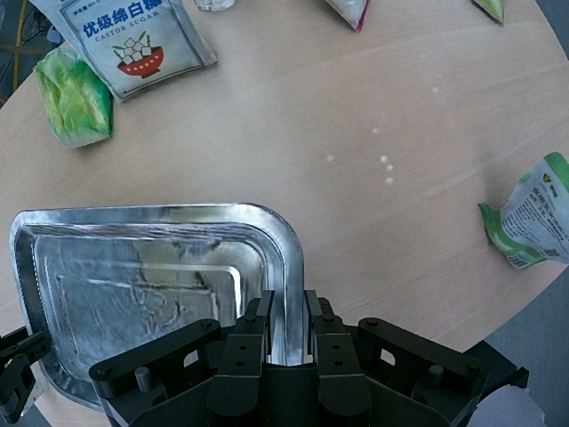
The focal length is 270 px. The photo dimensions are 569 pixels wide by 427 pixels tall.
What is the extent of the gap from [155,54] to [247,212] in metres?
0.21

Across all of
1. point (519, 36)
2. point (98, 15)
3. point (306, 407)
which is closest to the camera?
point (306, 407)

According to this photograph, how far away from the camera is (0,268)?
0.30m

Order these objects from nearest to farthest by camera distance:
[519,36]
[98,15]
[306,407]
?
1. [306,407]
2. [98,15]
3. [519,36]

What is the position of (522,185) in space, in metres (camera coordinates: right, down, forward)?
(0.239, -0.028, 0.196)

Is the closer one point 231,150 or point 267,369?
point 267,369

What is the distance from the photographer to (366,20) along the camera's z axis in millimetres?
268

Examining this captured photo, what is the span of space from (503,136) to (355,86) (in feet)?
0.73

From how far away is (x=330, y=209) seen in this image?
28.5 cm

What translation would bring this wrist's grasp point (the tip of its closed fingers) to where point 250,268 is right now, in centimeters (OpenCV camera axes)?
(-2.4, -2.1, 1.6)

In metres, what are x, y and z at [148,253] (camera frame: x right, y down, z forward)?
(-0.091, 0.026, 0.163)

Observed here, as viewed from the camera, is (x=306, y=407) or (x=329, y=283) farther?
(x=329, y=283)

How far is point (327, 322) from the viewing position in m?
0.11

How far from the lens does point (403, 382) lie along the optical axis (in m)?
0.08

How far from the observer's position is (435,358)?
0.07 meters

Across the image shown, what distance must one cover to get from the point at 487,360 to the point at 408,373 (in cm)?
50.0

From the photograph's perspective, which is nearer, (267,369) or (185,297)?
(267,369)

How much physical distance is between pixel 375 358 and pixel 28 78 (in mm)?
601

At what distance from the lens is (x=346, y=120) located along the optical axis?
0.28 meters

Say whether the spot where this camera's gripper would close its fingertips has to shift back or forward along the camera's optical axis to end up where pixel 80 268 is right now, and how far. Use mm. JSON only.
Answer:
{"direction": "forward", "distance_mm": 18}

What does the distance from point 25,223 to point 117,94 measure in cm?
18.9

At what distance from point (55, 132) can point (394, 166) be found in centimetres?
42.0

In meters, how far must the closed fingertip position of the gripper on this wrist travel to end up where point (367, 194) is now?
0.18

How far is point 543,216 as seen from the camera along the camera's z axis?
0.18m

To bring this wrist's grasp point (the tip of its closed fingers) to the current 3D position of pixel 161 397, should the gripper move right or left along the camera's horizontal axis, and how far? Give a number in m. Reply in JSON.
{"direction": "left", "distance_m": 0.042}

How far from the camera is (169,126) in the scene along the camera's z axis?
28.2cm

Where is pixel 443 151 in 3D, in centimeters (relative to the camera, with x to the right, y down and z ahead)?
(18.9, -7.4, 27.8)
